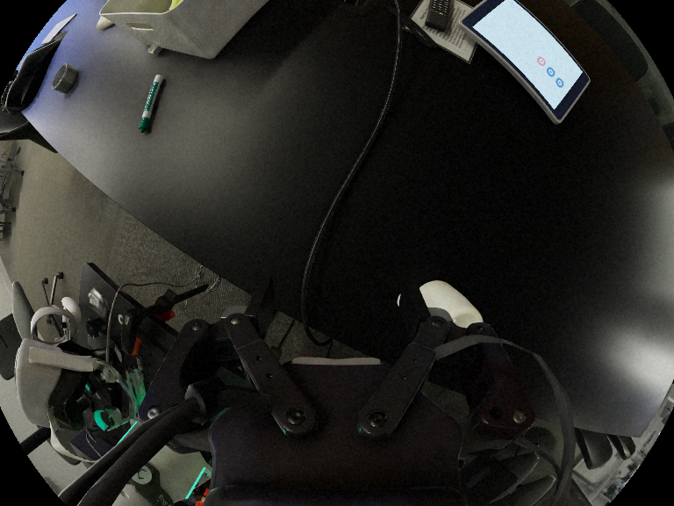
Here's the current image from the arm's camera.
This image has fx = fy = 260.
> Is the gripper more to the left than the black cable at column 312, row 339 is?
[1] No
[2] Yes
1
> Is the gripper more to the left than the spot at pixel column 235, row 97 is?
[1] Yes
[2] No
2
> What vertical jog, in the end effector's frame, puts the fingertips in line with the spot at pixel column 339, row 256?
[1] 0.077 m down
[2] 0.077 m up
1
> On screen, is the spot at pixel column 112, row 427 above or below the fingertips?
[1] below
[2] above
1
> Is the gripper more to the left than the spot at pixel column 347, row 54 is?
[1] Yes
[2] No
1
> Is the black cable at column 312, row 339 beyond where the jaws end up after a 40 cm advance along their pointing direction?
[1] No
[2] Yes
1
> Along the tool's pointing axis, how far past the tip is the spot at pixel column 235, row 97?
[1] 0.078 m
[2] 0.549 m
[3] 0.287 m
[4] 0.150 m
3
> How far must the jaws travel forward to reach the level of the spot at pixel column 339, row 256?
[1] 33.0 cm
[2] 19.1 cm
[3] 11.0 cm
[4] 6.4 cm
2
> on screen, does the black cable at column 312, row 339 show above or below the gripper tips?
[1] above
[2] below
2
